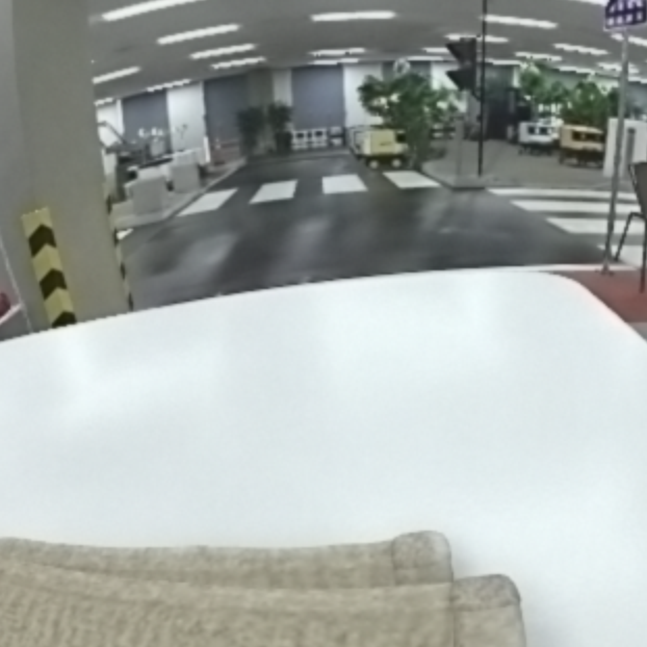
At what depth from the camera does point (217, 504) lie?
0.619 ft

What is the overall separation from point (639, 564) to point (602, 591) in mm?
18

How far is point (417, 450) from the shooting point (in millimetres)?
202

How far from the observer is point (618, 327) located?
0.289 m

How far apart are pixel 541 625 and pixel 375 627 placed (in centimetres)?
4.9

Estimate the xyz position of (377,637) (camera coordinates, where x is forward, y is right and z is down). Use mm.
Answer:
(114, 11, 79)

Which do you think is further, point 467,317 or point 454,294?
point 454,294

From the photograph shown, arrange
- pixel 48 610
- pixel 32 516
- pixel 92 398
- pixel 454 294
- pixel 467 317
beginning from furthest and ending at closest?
1. pixel 454 294
2. pixel 467 317
3. pixel 92 398
4. pixel 32 516
5. pixel 48 610

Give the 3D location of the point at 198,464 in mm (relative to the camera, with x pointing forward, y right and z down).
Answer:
(214, -55, 58)

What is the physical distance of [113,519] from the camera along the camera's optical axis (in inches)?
7.44

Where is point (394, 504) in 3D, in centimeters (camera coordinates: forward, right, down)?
(17.5, 2.4, 6.4)

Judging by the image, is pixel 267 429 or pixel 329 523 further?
pixel 267 429

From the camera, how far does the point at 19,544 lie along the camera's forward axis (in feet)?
0.578

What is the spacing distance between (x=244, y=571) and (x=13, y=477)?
6.06 inches

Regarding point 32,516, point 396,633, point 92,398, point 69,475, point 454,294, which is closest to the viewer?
point 396,633

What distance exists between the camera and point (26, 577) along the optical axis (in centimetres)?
15.3

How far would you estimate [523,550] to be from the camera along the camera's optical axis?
0.475 ft

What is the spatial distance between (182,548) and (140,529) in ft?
0.090

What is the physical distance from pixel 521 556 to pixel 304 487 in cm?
8.5

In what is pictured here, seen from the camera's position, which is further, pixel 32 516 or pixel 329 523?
pixel 32 516

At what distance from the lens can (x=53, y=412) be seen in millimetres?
281

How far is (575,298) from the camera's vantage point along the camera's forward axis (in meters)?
0.338
